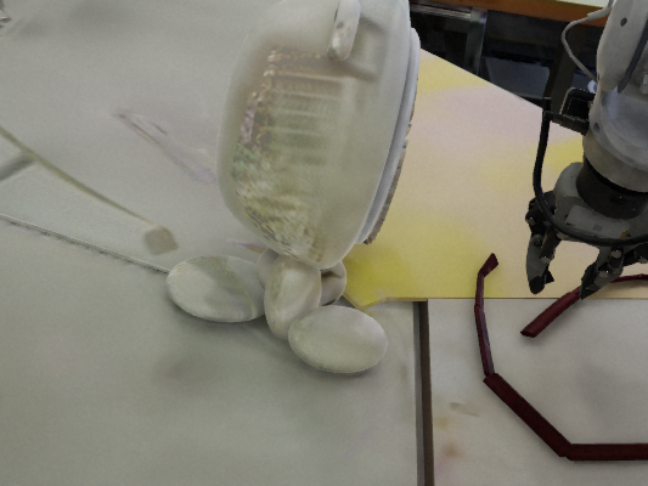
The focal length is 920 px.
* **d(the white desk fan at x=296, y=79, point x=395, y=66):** 7 centimeters
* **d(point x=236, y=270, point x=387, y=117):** 21 centimeters
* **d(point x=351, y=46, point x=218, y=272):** 24 centimeters
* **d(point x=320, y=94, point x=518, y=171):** 47 centimeters
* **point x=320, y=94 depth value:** 63 centimeters
